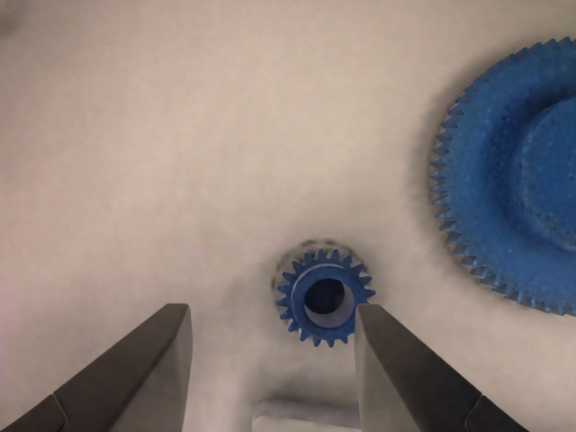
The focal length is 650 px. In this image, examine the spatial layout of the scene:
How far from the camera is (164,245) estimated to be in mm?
152

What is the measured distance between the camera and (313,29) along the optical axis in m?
0.154

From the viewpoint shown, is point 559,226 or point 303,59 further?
point 303,59

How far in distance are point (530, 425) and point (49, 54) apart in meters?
0.143

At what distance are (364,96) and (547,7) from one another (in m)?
0.049

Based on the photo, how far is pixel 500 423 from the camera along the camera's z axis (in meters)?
0.077

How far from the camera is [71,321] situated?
152mm

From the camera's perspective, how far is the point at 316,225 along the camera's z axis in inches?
6.01

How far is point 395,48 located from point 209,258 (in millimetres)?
67

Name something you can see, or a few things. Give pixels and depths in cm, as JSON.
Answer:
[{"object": "blue gear", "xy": [310, 271], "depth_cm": 13.3}]

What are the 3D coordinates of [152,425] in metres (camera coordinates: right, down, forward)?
(-0.019, 0.030, 0.092)

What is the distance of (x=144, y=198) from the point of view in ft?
0.501

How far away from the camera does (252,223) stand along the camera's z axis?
15.3cm

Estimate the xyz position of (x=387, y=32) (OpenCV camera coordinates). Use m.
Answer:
(0.024, -0.044, 0.154)

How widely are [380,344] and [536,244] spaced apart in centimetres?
6.2

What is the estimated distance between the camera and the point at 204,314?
152 millimetres
